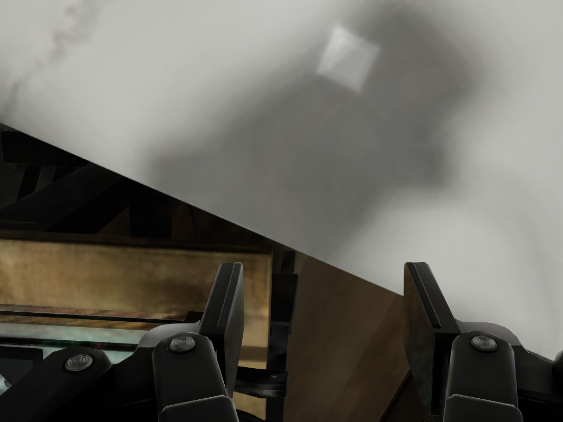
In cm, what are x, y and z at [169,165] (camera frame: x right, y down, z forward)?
(-5.9, -2.4, 29.7)

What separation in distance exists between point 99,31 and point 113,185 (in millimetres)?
561

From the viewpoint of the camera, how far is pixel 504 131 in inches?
10.99

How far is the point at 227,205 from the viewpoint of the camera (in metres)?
0.30

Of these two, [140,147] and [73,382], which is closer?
[73,382]

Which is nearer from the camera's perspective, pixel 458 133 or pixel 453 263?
pixel 458 133

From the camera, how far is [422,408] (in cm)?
121.1

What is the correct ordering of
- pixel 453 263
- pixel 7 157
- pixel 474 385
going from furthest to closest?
pixel 7 157 > pixel 453 263 > pixel 474 385

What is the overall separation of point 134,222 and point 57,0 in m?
0.91

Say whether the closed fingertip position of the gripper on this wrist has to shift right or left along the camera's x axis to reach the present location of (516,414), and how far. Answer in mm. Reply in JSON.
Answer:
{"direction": "right", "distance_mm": 24}

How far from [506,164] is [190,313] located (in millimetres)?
348

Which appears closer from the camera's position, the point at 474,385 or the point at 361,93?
the point at 474,385

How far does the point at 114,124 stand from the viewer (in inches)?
11.49

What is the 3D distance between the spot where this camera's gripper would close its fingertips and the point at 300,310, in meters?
1.21

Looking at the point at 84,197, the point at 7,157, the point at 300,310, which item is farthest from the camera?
the point at 300,310

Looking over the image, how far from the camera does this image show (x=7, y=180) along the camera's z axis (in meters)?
1.28

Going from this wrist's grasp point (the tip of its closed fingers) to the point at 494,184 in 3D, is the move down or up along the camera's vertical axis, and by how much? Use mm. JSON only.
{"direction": "up", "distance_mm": 37}

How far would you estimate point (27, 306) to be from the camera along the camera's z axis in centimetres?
54.9

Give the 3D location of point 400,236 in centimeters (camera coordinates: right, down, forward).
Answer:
(6.5, 1.4, 30.0)

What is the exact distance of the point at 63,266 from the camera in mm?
537

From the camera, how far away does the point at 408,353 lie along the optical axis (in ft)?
0.47

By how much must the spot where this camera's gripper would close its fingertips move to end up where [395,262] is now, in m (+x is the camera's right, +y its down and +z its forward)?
(0.051, 0.006, 0.148)

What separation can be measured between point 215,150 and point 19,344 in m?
0.35

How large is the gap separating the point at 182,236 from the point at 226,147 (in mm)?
1034

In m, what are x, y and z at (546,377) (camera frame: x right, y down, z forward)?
(0.052, 0.032, 0.106)

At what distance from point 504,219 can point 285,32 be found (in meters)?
0.15

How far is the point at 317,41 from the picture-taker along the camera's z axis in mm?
272
